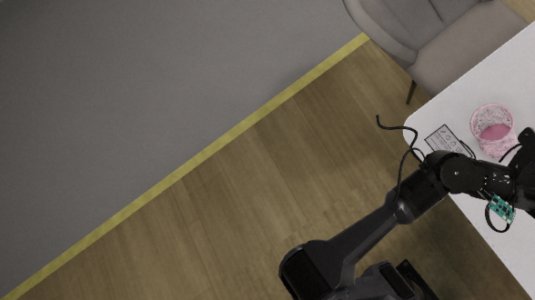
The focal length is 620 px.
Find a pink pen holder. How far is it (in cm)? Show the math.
Pixel: (488, 142)
Edges: (477, 139), (514, 118)
Span in pixels = sqrt((514 - 477)^2 + (139 - 118)^2) = 43 px
Physical span: about 8.2 cm
Distance from the camera = focal length * physical span / span in pixels = 620 * 8.2 / 43 = 118.2 cm
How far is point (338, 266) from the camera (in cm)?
84.7
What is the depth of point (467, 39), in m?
1.767
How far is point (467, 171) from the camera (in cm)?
87.7
